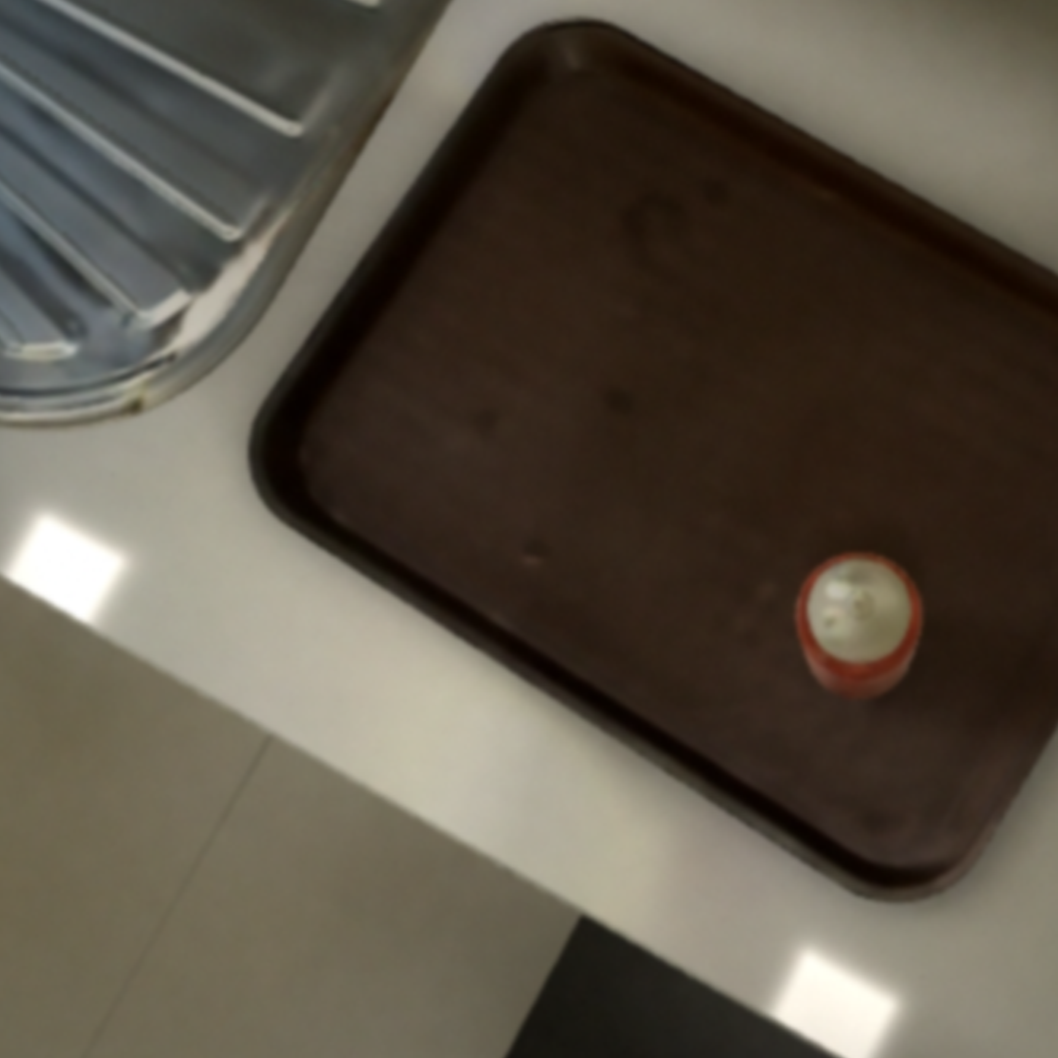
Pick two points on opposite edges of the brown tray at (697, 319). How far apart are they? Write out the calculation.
Physical span ~ 30.6 cm
Opposite edges: (572, 711), (891, 181)
Span in the image = sqrt((891 - 572)**2 + (711 - 181)**2) = 619 px
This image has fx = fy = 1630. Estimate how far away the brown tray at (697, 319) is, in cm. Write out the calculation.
Distance = focal length * physical span / span in the image = 1630 * 30.6 / 619 = 80.6 cm
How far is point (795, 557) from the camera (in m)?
0.803
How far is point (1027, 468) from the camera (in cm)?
80.2
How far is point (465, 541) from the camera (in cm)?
81.7
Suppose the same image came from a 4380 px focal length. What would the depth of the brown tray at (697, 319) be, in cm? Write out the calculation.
Distance = focal length * physical span / span in the image = 4380 * 30.6 / 619 = 216.5 cm
